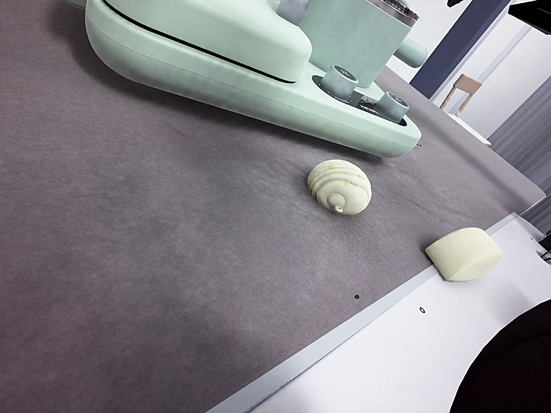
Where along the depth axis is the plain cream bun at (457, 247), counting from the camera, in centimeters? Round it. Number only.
31
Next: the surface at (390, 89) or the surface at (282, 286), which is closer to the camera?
surface at (282, 286)
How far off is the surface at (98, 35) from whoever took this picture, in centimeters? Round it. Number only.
24
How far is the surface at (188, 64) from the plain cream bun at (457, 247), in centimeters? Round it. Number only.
27
